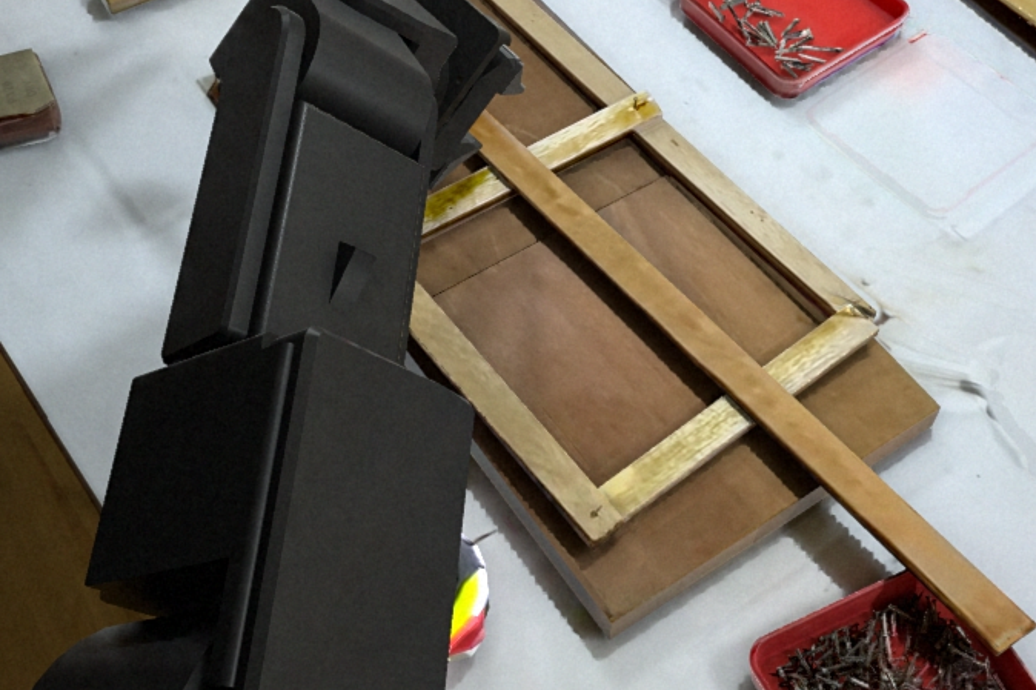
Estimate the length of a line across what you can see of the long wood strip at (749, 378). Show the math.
Physical span ≈ 2.4 cm
Endpoints: (730, 399), (761, 367)
Apparent span = √((761 - 730)² + (399 - 367)²) = 45 px
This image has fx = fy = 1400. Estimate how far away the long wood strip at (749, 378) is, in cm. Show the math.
Distance = focal length · physical span / apparent span = 1400 · 2.4 / 45 = 74.7 cm
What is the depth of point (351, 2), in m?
0.594
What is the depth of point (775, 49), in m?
0.936
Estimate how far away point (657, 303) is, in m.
0.759
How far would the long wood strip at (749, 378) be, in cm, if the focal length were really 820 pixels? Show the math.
Distance = focal length · physical span / apparent span = 820 · 2.4 / 45 = 43.7 cm
